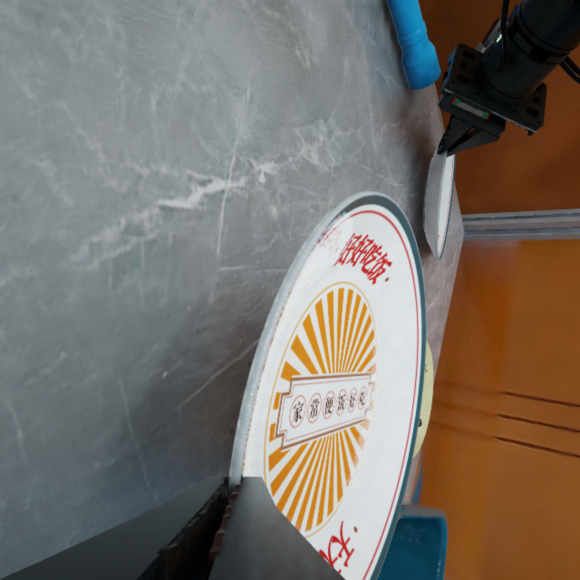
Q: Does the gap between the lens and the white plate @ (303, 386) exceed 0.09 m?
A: Yes.
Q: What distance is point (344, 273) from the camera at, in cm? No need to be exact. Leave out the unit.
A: 17
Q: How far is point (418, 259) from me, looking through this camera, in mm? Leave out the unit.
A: 206
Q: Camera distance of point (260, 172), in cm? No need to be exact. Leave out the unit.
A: 25
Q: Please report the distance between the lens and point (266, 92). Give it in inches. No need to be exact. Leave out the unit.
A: 10
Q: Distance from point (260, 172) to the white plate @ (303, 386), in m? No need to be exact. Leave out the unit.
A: 0.16
